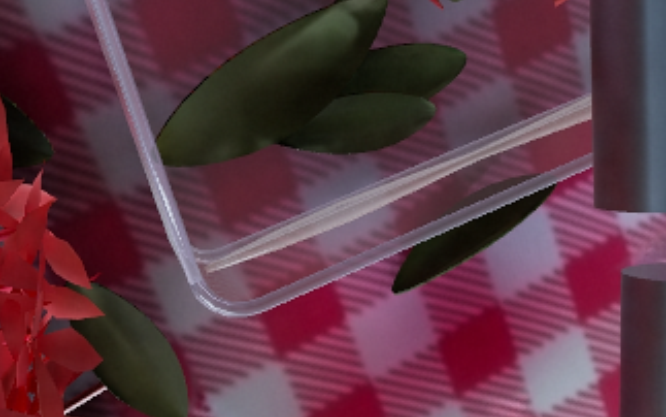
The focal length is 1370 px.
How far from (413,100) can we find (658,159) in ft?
0.236

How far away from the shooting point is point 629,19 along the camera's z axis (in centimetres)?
10.1

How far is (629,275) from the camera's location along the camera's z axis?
0.338 feet

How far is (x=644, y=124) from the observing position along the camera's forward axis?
101mm

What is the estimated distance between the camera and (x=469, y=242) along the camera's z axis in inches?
7.29

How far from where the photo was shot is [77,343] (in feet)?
0.470

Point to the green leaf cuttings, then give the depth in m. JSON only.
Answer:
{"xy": [289, 89], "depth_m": 0.160}

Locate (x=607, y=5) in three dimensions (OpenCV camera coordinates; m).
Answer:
(0.021, -0.015, 0.103)

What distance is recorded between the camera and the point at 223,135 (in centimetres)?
15.8

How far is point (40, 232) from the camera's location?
5.60 inches

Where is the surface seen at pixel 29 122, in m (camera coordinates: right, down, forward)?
(-0.033, -0.009, 0.153)

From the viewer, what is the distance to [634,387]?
10.3 cm
